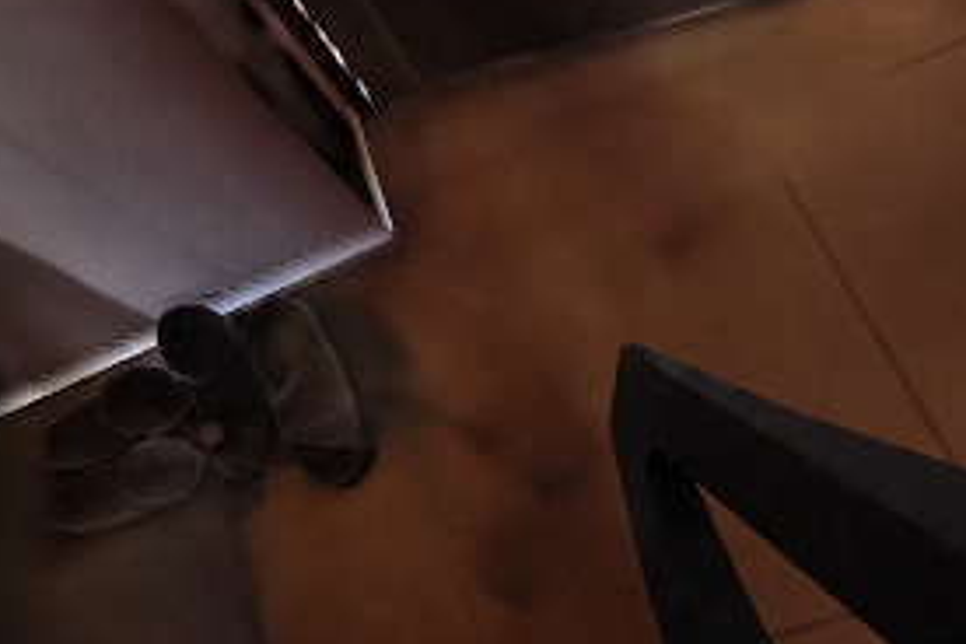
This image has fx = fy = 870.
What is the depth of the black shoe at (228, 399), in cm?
109.2
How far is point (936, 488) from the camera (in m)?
0.06
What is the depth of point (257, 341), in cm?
109.8
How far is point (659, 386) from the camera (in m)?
0.10
